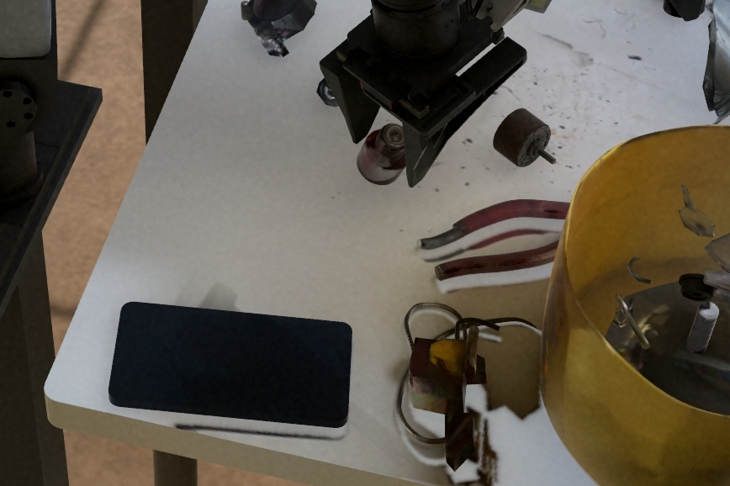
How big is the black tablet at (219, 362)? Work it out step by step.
Actual size ≈ 15.5 cm
Edges: (114, 352), (349, 376)
Size in pixels = √((349 - 114)² + (376 - 352)²) = 236 px
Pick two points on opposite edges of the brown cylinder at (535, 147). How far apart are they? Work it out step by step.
Actual size ≈ 4.8 cm
Edges: (501, 122), (555, 162)
Size in pixels = √((555 - 501)² + (162 - 122)²) = 67 px
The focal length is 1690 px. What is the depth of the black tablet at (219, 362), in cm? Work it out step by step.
Depth = focal length · actual size / size in pixels = 1690 · 15.5 / 236 = 111.0 cm
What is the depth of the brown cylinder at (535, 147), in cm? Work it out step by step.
Depth = focal length · actual size / size in pixels = 1690 · 4.8 / 67 = 121.1 cm
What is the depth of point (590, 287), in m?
1.155
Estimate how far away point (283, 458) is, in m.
1.075
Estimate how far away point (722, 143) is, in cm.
109.8
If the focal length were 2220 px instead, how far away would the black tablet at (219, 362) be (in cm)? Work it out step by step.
Depth = focal length · actual size / size in pixels = 2220 · 15.5 / 236 = 145.8 cm
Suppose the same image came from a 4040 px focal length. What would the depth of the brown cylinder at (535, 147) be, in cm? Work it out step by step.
Depth = focal length · actual size / size in pixels = 4040 · 4.8 / 67 = 289.4 cm
